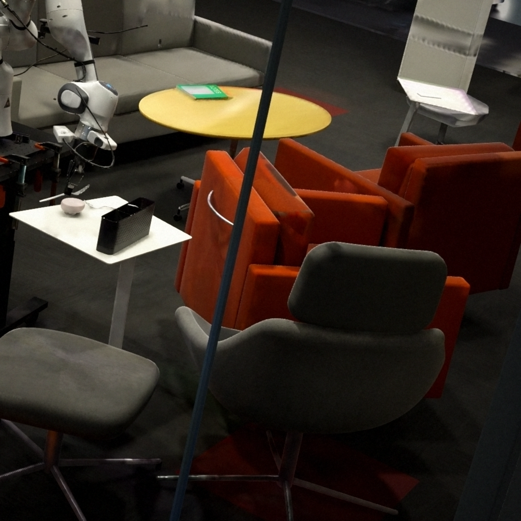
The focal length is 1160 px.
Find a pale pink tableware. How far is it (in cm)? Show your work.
Position in the image: (75, 204)
Edges: (60, 206), (84, 206)
Span in the image = 84 - 60 = 24 px
Physical span ≈ 7.7 cm
Depth = focal length · physical span / span in the image = 1160 · 7.7 / 24 = 372.2 cm
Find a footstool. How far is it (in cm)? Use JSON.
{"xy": [59, 365], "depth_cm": 333.5}
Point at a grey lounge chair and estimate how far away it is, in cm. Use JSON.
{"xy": [340, 298], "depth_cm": 301.3}
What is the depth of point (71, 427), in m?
3.10
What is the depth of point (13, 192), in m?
3.96
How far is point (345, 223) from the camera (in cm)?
462.3
